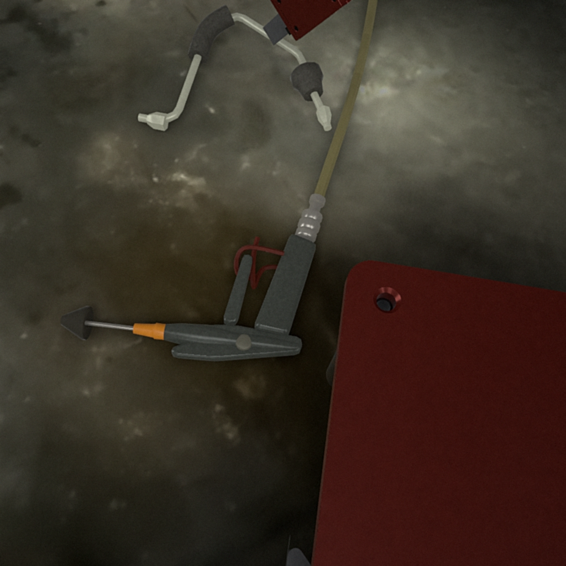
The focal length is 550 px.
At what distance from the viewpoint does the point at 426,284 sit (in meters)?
0.254

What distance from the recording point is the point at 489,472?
222mm

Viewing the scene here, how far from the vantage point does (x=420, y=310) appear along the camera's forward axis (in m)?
0.248

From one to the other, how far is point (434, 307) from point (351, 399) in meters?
0.058

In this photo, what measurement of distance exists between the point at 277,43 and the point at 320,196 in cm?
18.9

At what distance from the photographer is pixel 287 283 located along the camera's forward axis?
1.694ft

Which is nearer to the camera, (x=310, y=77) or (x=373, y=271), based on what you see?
(x=373, y=271)

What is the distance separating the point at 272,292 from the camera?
0.512 m

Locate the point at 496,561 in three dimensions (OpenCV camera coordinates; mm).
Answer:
(80, 105, 208)

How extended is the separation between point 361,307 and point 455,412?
59mm

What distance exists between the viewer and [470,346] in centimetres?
24.3

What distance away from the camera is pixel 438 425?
228mm

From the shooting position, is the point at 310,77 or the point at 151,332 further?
the point at 310,77

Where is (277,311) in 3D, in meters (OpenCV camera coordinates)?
(-0.005, 0.026, 0.505)

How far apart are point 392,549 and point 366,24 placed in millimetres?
626

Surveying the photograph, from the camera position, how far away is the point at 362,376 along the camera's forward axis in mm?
234

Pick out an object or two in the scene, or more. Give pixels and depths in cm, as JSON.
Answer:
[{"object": "yellow air hose", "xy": [351, 101], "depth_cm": 62.2}, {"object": "grey air blower gun", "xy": [281, 312], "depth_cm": 50.5}, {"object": "white tube", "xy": [199, 47], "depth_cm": 60.9}]

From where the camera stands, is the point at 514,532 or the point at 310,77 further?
the point at 310,77
